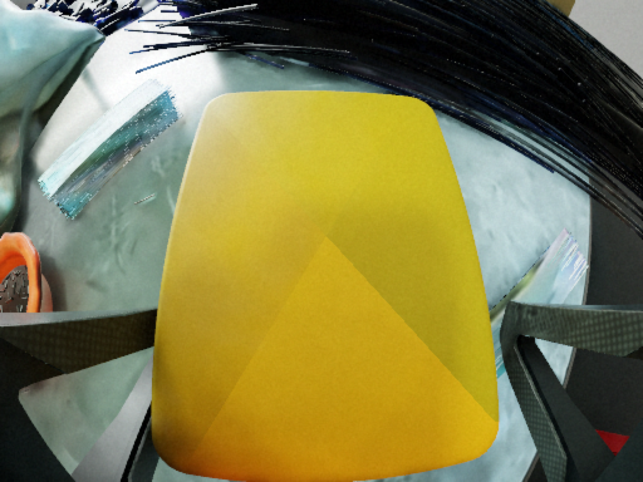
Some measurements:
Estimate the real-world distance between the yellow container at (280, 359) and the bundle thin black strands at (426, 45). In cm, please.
20.0
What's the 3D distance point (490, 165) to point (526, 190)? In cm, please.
2.8
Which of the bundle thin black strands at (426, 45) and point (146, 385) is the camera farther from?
bundle thin black strands at (426, 45)
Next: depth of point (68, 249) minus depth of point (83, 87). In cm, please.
-6.3
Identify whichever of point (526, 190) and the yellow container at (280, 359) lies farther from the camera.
point (526, 190)
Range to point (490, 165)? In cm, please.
15.8
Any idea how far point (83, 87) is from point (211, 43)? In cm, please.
13.4
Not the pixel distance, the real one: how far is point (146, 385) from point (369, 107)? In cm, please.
10.5
